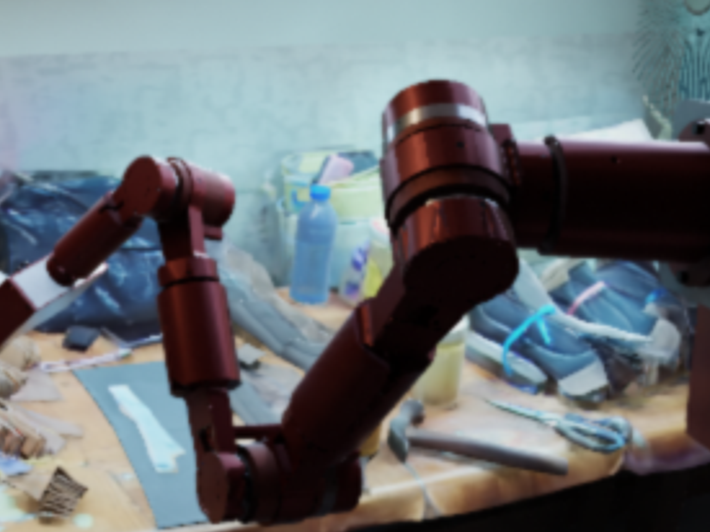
### Give the depth of the grey rectangular sheet at 174,497 relative to the camera. In feet, please.
5.0 feet

### If I'm looking through this camera, how far away is point 654,163 in feet?
3.4 feet

### If I'm looking through this camera, how far away is the hammer at 502,455 in feet?
5.5 feet

### Any idea how far the hammer at 502,455 is from the grey rectangular sheet at 174,497 in feet?
1.3 feet

### What's the depth to point 455,6 in feet?
7.5 feet

### Give me the depth of point 427,9. In feet, please.
7.4 feet

### Can you tell if point 429,530 is closer to the camera than point 184,373?
nope

